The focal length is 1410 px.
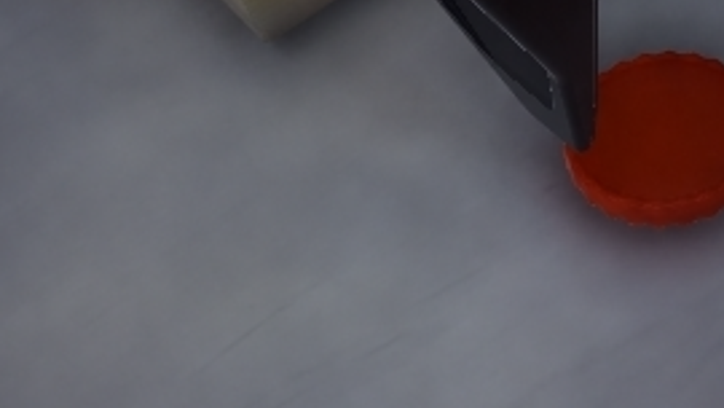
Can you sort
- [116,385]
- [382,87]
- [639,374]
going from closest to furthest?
[639,374] < [116,385] < [382,87]

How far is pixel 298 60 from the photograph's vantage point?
10.37 inches

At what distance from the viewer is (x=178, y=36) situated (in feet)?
0.902

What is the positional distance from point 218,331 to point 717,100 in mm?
89

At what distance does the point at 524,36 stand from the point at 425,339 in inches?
2.67

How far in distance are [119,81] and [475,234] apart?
8.1 centimetres

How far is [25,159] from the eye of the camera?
0.869 ft

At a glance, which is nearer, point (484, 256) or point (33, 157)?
point (484, 256)

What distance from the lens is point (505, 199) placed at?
0.766 feet

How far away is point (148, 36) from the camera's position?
27.7 cm

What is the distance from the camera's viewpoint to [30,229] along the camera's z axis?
0.254 meters

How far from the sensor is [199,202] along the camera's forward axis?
9.80 inches

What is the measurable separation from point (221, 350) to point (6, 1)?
0.103m

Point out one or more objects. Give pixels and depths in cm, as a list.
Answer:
- red disc (685, 116): 22.7 cm

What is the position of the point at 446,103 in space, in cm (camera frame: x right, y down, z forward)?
(1.5, -1.8, 24.9)

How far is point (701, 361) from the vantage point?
0.207 meters

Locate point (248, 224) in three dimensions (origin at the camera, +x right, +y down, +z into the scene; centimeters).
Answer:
(-2.0, 0.3, 24.3)

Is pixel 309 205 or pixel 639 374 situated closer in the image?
pixel 639 374
